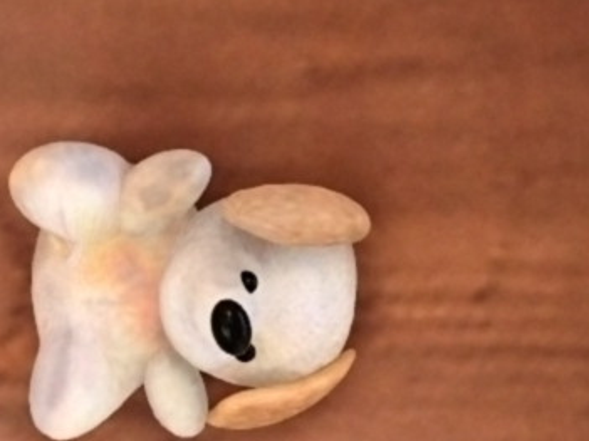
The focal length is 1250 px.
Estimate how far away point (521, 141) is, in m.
0.23
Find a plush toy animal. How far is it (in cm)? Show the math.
Position in the image: (200, 297)
Edge pixels: (32, 291), (357, 283)
Apparent size = √((357 - 32)² + (291 - 283)²) = 325 px
True size ≈ 5.7 cm
Depth = focal length × true size / apparent size = 1250 × 5.7 / 325 = 21.9 cm
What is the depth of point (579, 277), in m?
0.23
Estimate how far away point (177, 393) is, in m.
0.21
